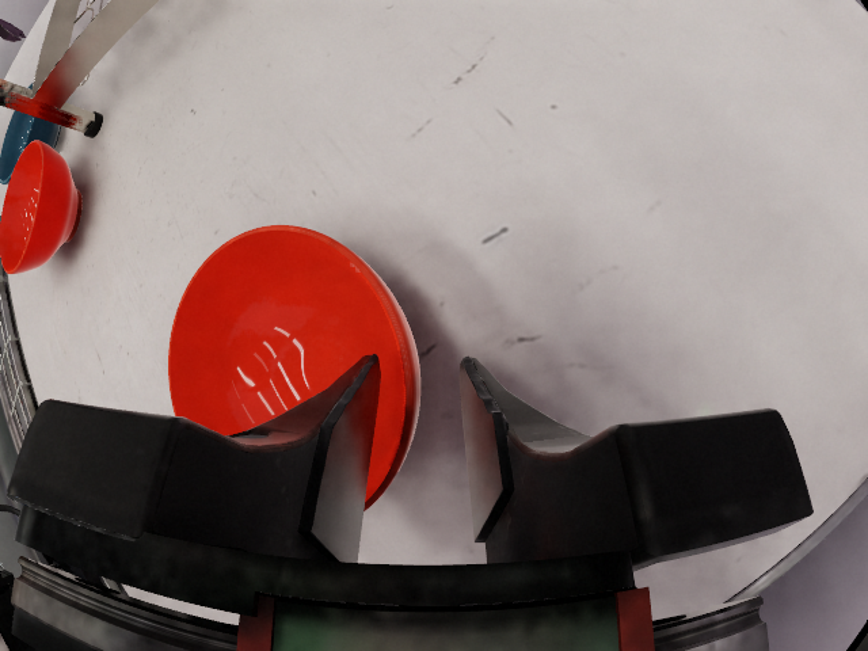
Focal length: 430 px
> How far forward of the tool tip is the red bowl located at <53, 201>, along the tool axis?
134 mm.
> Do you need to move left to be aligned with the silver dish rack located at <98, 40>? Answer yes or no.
Yes.
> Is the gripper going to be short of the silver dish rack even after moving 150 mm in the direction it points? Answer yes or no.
Yes.
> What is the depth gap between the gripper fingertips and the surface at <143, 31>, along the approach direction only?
291 mm.
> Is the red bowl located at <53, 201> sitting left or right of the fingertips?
Left.
